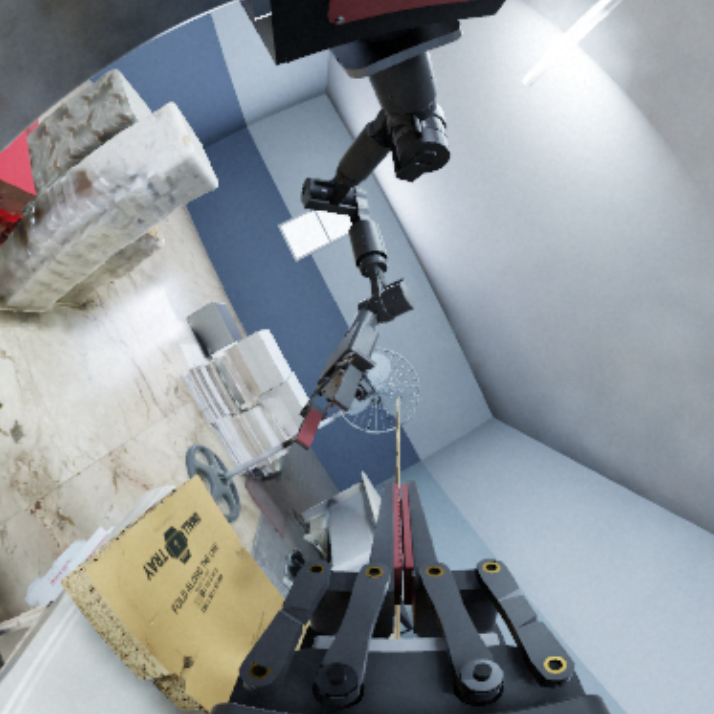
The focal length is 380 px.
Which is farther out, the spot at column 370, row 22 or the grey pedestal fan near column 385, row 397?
grey pedestal fan near column 385, row 397
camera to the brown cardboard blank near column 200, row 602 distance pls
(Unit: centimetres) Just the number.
28.6
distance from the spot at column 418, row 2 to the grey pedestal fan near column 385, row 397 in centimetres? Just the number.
172.1
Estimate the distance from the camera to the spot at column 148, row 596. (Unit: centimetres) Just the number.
23.1
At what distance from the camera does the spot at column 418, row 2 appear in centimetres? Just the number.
24.0
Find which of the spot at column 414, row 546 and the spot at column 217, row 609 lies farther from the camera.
spot at column 217, row 609
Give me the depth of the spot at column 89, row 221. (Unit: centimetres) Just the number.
88.9
